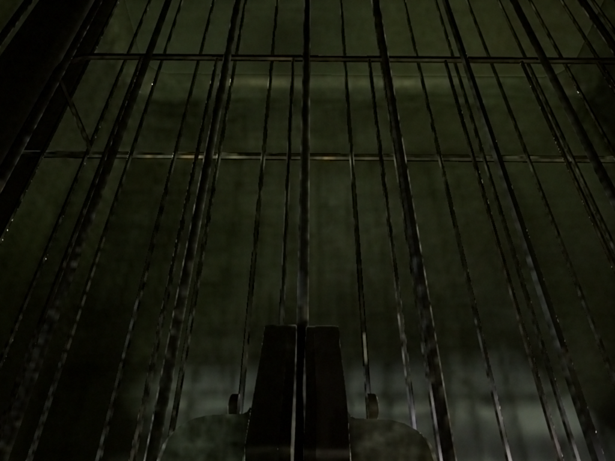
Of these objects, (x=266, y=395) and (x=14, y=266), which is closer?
(x=266, y=395)

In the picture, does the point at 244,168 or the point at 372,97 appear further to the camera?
the point at 244,168

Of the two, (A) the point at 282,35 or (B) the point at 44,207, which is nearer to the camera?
(B) the point at 44,207

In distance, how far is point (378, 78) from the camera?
56.3 cm

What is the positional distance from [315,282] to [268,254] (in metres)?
0.049

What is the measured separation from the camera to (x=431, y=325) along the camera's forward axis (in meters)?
0.107

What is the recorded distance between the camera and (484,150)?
0.521m

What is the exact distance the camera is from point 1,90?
311mm

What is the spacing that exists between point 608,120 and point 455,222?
1.185ft

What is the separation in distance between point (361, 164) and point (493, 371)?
0.233 m

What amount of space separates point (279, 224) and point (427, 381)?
0.263m

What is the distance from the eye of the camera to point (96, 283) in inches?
16.43

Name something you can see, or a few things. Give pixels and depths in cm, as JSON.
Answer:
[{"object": "wire rack", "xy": [151, 370], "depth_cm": 16.2}, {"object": "oven rack", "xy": [176, 327], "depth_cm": 10.7}]

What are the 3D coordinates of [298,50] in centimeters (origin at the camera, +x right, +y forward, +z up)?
(-0.9, 53.9, 19.2)

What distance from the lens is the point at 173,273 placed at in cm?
18.6

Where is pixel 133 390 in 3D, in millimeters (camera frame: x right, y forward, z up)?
(-124, 361, -114)

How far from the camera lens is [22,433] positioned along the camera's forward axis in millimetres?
339

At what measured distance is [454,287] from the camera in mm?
416
